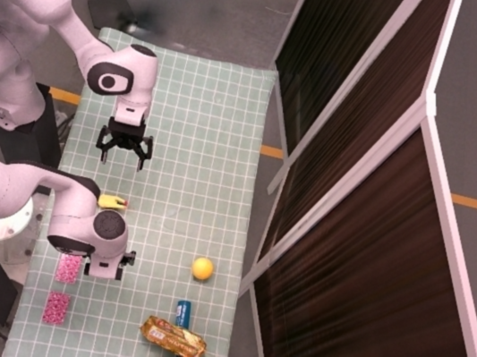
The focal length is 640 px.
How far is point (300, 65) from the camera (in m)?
2.460
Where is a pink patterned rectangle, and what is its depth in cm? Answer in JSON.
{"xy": [65, 269], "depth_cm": 183.6}
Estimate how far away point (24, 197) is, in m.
1.296
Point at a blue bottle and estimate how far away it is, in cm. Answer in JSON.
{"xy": [182, 306], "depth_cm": 183.9}
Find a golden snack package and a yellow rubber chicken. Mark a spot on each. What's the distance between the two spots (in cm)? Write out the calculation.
Golden snack package: at (164, 337), depth ≈ 177.4 cm
Yellow rubber chicken: at (112, 200), depth ≈ 191.1 cm
Gap in the image plane ≈ 41.2 cm
Depth gap = 191.1 - 177.4 = 13.7 cm
Distance = √(gap in the image plane² + depth gap²) = √(41.2² + 13.7²) = 43.4 cm
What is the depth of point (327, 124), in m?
2.173
